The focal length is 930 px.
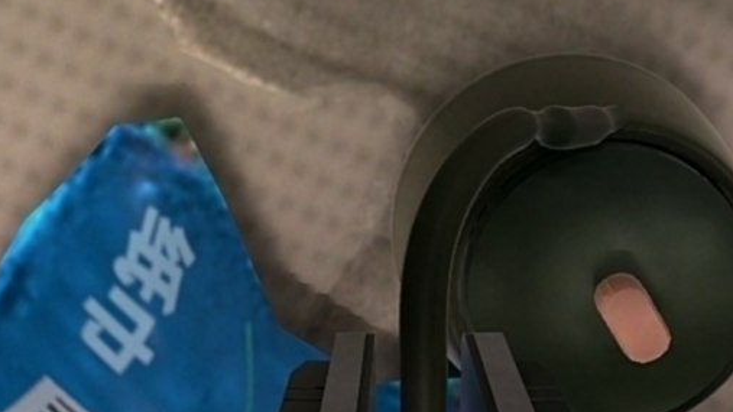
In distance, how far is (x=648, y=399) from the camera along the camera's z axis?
0.705ft

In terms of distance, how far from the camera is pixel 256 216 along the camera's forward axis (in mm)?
275

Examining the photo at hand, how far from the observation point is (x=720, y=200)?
206 mm

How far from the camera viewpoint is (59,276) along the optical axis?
244 mm

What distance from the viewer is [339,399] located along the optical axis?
0.136 metres

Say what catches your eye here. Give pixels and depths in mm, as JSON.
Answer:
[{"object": "dark green teapot", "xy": [646, 237], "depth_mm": 204}]

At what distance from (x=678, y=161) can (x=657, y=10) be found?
0.069m

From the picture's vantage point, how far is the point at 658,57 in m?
0.262

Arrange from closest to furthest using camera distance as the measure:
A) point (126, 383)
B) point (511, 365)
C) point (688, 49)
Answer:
1. point (511, 365)
2. point (126, 383)
3. point (688, 49)

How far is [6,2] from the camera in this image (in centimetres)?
26.2

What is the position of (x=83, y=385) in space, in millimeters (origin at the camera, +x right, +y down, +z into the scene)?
(-71, 45, 240)

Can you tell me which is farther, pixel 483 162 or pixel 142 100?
pixel 142 100

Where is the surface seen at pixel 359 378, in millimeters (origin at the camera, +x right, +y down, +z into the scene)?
(-1, 26, 143)

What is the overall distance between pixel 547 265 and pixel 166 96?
124mm

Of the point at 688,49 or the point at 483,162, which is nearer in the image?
the point at 483,162

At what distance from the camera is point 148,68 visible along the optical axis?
26.6 cm

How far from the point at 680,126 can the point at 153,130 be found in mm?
134

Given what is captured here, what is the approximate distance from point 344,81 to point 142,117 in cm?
6.0
